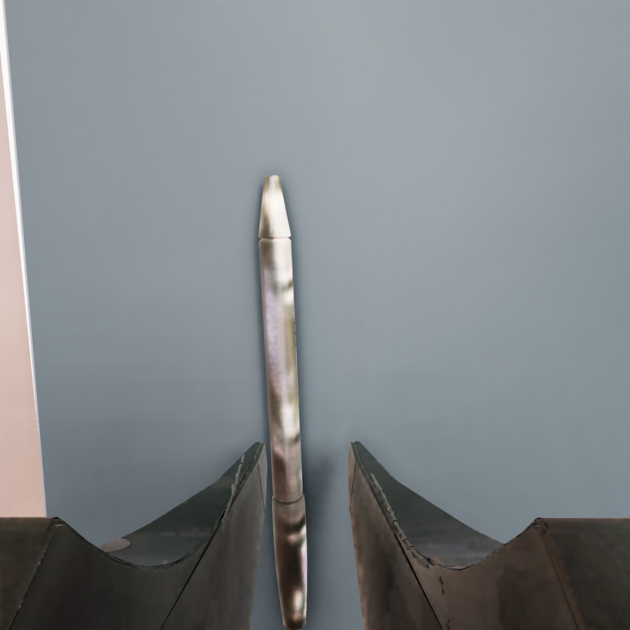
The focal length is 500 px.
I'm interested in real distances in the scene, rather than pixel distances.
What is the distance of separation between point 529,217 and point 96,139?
0.130m

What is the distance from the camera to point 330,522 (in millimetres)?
169

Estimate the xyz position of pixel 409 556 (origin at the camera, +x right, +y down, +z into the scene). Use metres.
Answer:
(0.013, 0.034, 0.071)

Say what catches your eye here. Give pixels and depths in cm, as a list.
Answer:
- pen (292, 596): 16.2 cm

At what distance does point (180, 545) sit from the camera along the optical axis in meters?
0.072

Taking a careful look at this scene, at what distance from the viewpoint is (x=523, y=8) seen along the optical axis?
0.473ft

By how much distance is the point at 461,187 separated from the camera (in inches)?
5.98

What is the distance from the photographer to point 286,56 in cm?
14.3

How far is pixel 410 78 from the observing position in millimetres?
146

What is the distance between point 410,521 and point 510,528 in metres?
0.110

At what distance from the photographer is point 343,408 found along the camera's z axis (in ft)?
0.532

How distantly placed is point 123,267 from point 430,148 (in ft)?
0.321

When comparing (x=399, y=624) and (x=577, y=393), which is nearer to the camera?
(x=399, y=624)

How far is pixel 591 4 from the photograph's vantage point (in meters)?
0.145

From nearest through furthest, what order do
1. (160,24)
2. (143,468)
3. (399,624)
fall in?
(399,624) < (160,24) < (143,468)

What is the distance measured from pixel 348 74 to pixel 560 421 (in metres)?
0.129

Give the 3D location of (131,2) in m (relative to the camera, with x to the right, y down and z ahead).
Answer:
(-0.050, -0.086, 0.138)

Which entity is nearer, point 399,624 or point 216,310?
point 399,624
